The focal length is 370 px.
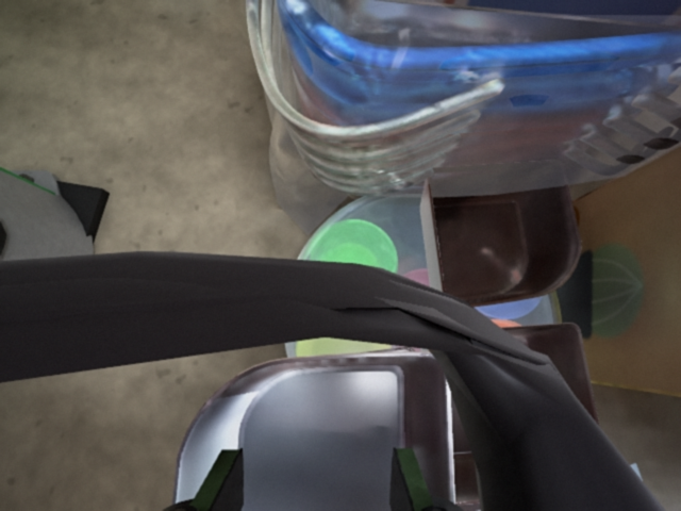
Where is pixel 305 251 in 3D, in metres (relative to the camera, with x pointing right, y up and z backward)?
(-0.029, 0.003, -0.309)

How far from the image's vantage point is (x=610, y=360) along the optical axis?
0.807ft

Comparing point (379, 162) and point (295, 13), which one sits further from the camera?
point (379, 162)

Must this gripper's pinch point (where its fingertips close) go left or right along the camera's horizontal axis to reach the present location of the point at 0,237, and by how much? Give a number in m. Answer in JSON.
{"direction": "left", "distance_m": 0.244}

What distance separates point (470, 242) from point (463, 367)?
30.1cm

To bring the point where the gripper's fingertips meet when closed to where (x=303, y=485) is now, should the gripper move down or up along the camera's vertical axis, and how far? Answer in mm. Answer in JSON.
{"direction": "down", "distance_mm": 20}

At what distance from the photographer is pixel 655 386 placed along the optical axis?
0.684 feet

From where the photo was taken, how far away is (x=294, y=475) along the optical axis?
0.603ft

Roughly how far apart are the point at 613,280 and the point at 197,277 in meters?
0.298

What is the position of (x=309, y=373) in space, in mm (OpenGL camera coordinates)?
(-16, -61, -194)

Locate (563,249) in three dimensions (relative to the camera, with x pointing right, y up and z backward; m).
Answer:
(0.160, 0.004, -0.269)

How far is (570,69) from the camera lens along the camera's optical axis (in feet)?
0.503

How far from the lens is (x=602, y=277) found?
0.868 ft

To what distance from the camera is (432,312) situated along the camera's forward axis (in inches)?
1.38

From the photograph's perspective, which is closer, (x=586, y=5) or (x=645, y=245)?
(x=586, y=5)

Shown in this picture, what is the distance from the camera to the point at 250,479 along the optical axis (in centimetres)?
18.3

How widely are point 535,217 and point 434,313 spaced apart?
303 millimetres

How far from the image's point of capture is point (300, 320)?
1.05 inches

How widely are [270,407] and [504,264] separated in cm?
21.8

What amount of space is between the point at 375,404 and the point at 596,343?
17.6cm

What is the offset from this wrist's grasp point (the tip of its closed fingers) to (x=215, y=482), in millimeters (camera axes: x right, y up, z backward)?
(-35, 12, 30)

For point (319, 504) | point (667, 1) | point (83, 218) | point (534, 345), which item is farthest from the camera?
point (83, 218)

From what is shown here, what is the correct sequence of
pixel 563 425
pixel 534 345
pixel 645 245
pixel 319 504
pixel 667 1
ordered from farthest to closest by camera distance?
pixel 534 345 > pixel 645 245 > pixel 319 504 > pixel 667 1 > pixel 563 425

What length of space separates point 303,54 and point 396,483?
7.40 inches

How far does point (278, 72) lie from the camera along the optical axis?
0.217 m

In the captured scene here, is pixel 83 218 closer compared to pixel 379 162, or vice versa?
pixel 379 162

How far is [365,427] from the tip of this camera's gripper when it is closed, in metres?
0.034
